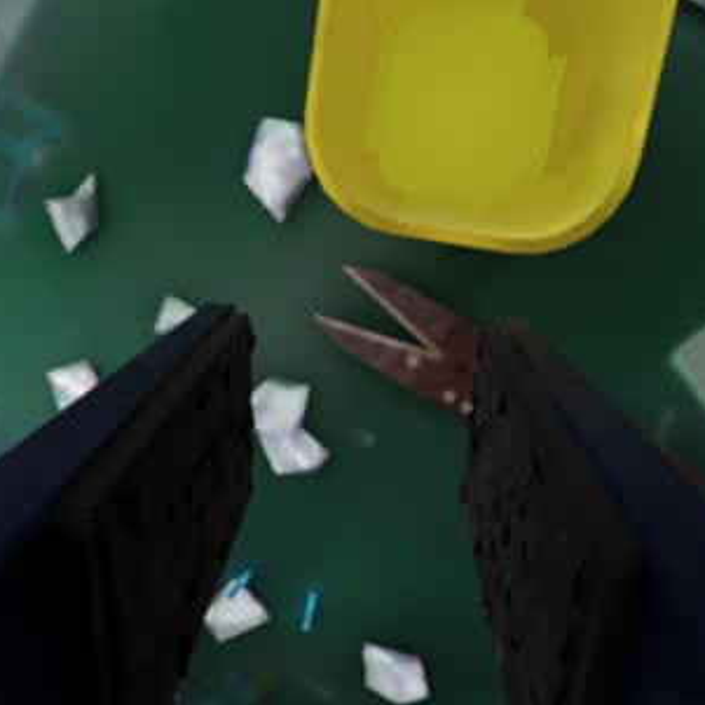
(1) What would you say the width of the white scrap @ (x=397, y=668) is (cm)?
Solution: 1.7 cm.
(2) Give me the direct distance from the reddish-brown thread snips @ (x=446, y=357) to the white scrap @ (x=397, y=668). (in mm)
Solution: 87 mm.
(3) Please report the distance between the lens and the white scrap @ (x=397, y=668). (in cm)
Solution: 18.9 cm.
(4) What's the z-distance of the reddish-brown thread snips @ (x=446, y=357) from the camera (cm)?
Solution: 16.8 cm.
